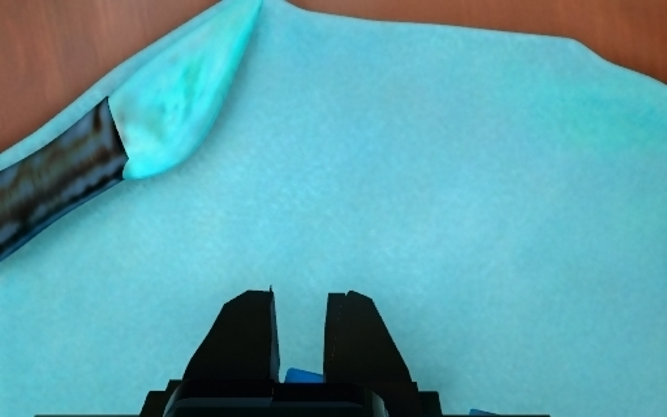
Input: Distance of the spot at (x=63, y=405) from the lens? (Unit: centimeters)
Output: 17.1 centimeters from the camera.
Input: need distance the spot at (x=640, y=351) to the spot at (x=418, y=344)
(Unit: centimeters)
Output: That's roughly 6.6 centimeters.
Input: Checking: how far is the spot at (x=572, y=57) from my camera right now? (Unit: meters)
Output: Roughly 0.167 meters from the viewpoint.
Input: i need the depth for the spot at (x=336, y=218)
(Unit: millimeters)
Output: The depth is 169 millimeters.
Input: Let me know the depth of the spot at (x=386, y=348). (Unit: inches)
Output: Around 4.7 inches.
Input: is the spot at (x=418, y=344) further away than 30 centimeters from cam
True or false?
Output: False.
